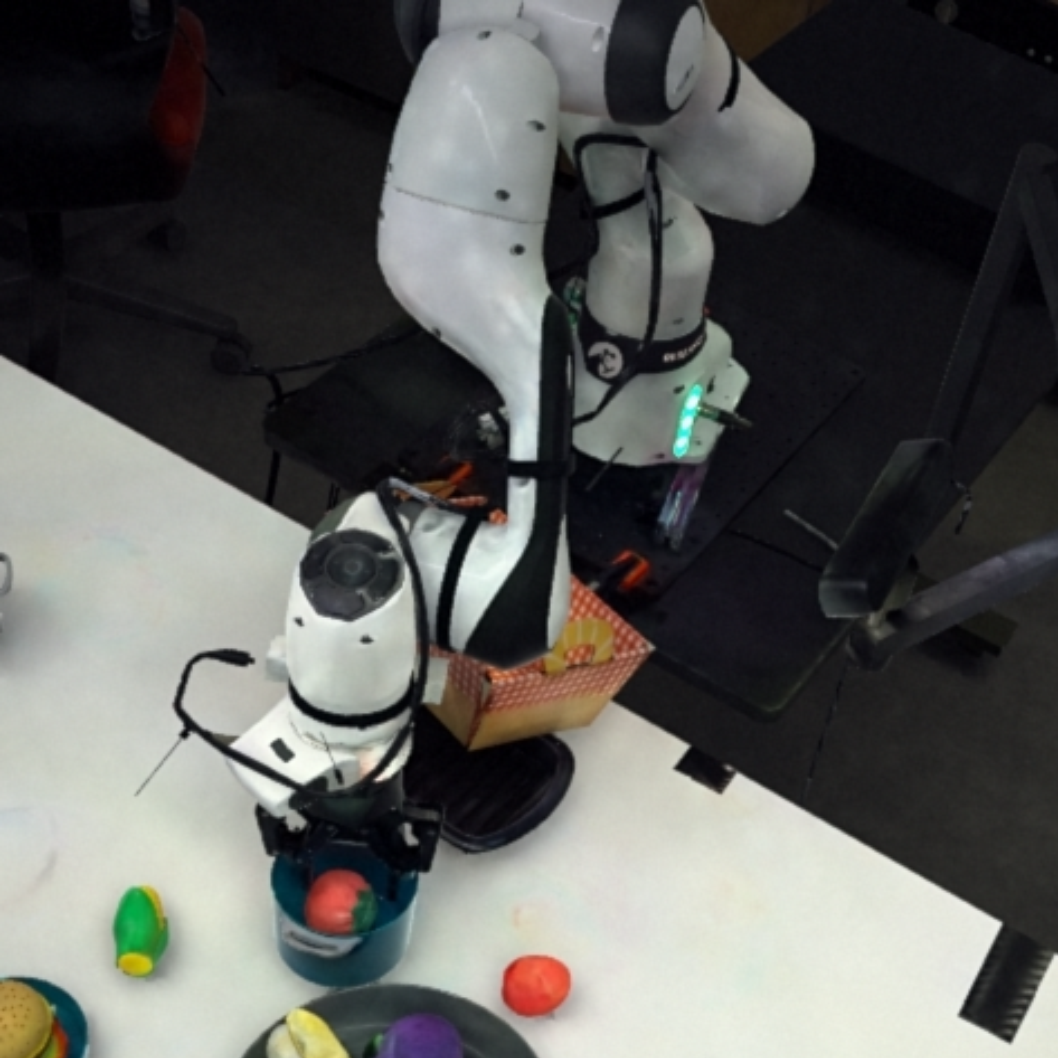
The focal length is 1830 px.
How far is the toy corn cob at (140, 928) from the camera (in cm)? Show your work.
Physical size ≈ 7.1 cm
Opposite edges: (140, 885), (140, 977)
Size in pixels = 977 − 885 = 92 px
Depth = focal length × physical size ÷ size in pixels = 1830 × 7.1 ÷ 92 = 141.2 cm
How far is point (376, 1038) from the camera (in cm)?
136.5
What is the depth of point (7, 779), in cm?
152.9
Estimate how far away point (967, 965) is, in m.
1.58
